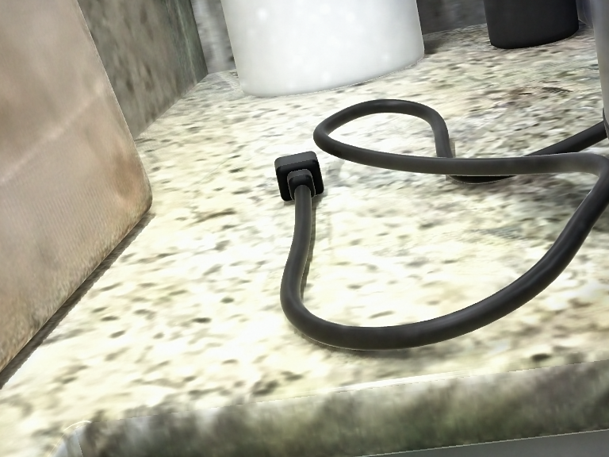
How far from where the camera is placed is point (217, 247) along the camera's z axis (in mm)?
526

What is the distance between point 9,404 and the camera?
40.2cm

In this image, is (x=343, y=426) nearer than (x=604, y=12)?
Yes

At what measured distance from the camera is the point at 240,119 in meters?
0.80

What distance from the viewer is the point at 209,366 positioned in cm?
39.7

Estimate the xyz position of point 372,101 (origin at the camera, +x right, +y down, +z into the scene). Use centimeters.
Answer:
(4.0, -7.5, 65.0)

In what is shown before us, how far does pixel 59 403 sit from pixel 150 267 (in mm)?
133

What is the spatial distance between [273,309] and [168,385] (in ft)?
0.21

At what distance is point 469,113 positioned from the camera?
67.2 cm

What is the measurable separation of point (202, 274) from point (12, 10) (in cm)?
14.8

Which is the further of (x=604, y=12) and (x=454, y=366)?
(x=604, y=12)

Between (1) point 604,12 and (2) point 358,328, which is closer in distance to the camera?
(2) point 358,328

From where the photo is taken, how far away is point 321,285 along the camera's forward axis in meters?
0.45

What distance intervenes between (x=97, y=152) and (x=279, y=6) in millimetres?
310

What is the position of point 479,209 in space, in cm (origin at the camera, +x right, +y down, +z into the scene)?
(7.8, -0.8, 49.7)

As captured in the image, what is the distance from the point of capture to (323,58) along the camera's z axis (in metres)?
0.83

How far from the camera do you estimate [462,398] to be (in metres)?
0.35
